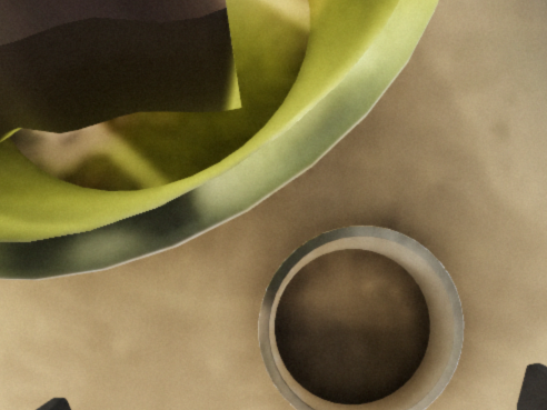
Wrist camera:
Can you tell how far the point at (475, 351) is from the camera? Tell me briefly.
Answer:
That's 16.3 cm.
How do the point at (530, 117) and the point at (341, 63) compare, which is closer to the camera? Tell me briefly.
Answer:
The closer one is the point at (341, 63).
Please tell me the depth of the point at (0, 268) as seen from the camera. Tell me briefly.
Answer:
Roughly 9.7 cm from the viewpoint.
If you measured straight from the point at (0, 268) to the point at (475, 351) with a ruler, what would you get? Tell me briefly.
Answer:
The distance is about 14.1 cm.
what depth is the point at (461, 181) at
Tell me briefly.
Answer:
17.4 cm from the camera.
